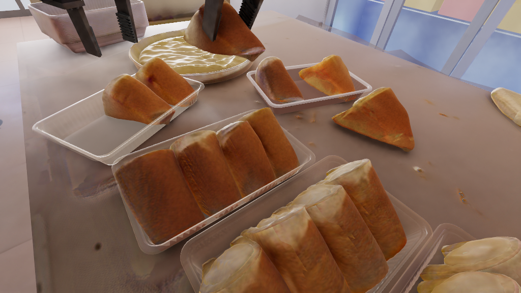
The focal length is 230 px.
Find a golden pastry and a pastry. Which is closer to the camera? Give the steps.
Golden pastry: pixel (391, 126), depth ≈ 33.2 cm
Pastry: pixel (271, 68), depth ≈ 38.6 cm
Comparison: 33.2 < 38.6
Answer: golden pastry
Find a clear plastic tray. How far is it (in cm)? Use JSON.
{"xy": [75, 122], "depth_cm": 33.4}
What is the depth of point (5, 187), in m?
1.289
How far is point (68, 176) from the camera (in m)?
0.278
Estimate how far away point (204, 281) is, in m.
0.174
